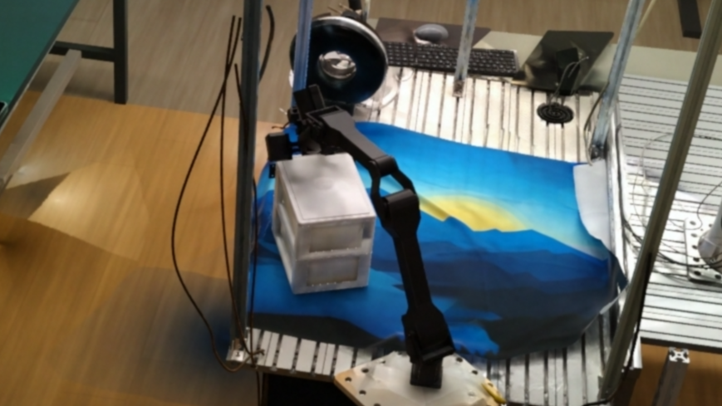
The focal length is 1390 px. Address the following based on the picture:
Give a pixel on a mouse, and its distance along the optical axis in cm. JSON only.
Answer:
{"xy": [423, 31], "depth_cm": 393.5}

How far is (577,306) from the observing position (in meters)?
3.076

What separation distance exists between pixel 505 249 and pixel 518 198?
0.206 meters

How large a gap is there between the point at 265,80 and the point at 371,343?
2.267m

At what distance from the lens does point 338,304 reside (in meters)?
3.019

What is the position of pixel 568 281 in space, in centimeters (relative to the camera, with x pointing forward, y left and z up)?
(314.8, -47.1, -17.7)

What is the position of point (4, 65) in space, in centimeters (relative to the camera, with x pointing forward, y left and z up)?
(364.3, 92.9, 36.0)

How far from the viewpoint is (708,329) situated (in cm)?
295.8

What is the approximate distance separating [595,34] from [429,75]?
554 millimetres

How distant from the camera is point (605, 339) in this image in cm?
300.6

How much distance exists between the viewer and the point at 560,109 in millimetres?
3700

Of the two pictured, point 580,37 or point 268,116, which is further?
point 268,116

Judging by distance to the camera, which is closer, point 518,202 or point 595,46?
point 518,202

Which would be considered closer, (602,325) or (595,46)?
(602,325)

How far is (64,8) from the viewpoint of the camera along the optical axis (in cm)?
389.2

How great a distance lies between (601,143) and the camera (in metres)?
3.516

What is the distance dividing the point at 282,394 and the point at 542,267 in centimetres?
66.4

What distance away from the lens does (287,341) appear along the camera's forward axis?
291.5cm
